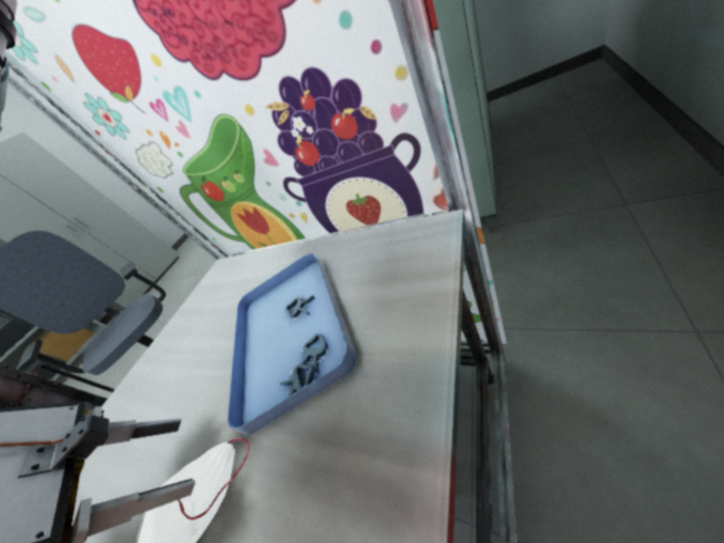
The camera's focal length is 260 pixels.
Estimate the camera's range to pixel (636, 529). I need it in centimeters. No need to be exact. 62
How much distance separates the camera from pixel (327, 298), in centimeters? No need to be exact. 44
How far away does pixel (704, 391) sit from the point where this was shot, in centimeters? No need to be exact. 71
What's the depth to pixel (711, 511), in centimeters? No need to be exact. 60
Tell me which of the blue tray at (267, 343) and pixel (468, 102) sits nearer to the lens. blue tray at (267, 343)
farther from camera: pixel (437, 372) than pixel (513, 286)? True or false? false
